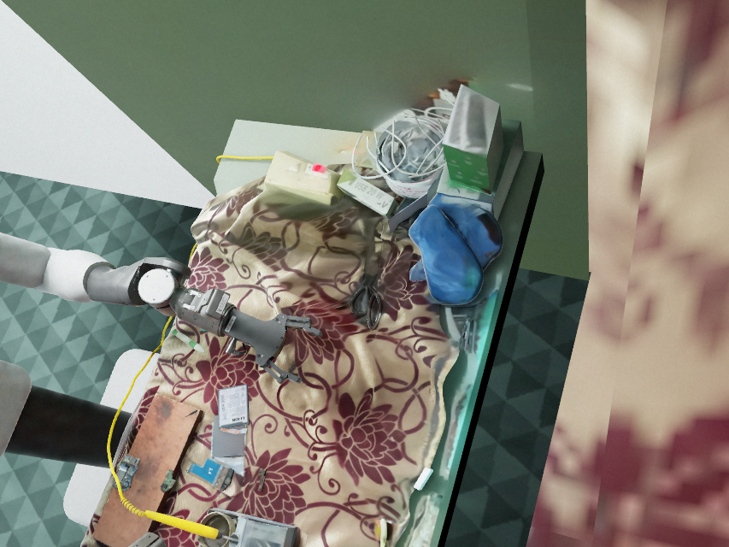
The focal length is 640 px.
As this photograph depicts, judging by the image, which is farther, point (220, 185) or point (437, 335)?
point (220, 185)

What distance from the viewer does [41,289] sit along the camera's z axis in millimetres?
1210

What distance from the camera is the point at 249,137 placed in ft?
4.815

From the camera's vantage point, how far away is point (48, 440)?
1219mm

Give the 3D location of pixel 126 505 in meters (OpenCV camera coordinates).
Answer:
(-0.379, 0.370, 1.021)

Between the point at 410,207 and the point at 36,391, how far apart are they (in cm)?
78.7

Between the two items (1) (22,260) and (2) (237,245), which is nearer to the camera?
(1) (22,260)

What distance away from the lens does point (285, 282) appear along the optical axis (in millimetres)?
1258

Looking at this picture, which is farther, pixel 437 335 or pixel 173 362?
pixel 173 362

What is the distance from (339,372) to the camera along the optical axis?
117.8 centimetres

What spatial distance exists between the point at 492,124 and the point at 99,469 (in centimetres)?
137.3

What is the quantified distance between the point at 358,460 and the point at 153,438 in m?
0.418

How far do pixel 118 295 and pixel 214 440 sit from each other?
334mm

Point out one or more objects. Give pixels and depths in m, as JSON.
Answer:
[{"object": "wooden board", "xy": [161, 421], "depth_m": 1.240}, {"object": "green box", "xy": [478, 118], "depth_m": 1.041}, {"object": "blue pouch", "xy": [446, 242], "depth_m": 1.128}, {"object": "white tub", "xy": [407, 166], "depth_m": 1.215}]

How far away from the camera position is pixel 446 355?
1106 millimetres

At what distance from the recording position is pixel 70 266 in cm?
113.9

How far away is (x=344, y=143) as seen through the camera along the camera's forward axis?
4.511 ft

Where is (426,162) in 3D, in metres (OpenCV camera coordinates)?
(0.118, -0.209, 1.210)
